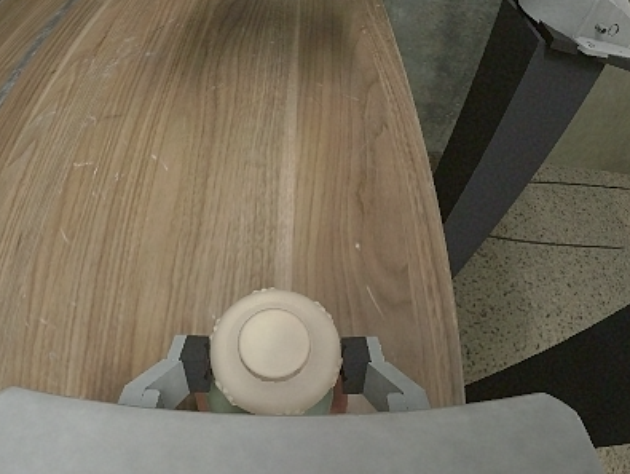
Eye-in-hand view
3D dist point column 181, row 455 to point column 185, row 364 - 2.0 in.
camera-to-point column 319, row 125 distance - 12.6 in.
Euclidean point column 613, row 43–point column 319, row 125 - 20.2 in.
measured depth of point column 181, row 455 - 3.5 in.
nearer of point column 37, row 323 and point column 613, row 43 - Point column 37, row 323.
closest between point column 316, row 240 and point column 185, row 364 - Point column 185, row 364.
